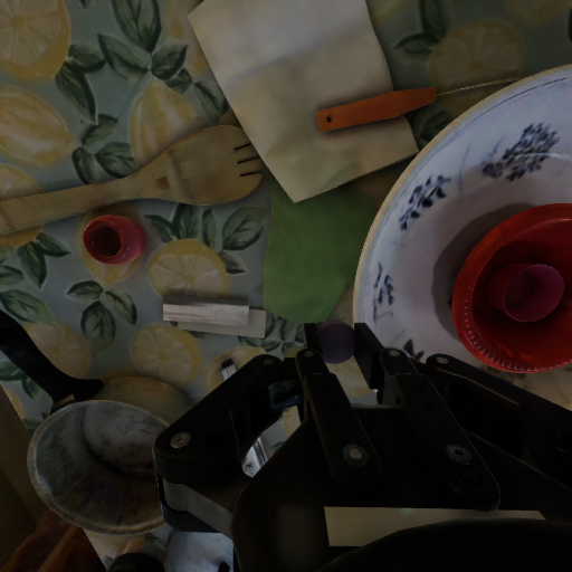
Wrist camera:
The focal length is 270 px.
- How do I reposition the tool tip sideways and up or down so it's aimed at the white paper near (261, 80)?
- left 5.2 cm, then up 18.8 cm
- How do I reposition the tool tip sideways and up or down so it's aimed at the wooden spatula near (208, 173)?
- left 10.3 cm, then up 11.2 cm
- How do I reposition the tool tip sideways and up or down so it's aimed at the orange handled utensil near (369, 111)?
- right 4.2 cm, then up 16.2 cm
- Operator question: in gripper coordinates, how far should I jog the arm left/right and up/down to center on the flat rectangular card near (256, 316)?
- left 6.2 cm, then down 3.1 cm
